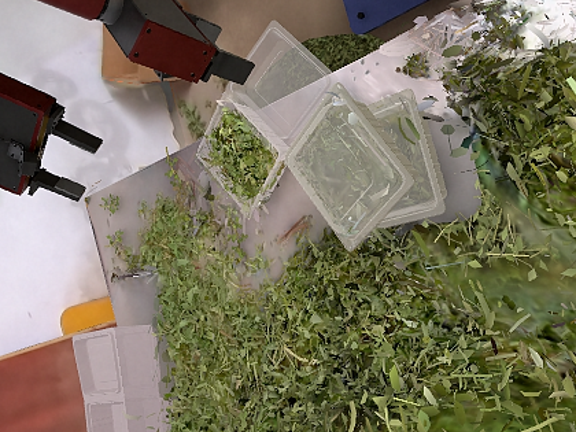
- Please identify which of the spot at pixel 292,265 and the closed container seen at 354,151 is nearest the camera.
= closed container seen at 354,151
- Compute the depth of the spot at pixel 174,273 in camera coordinates. Use inches. Number only.
= 40.4
- In this image, which is closer: the spot at pixel 542,56 or the spot at pixel 174,388?
= spot at pixel 542,56
- How far away from the viewer does the spot at pixel 246,118 sit (inches)? Number only.
= 33.0
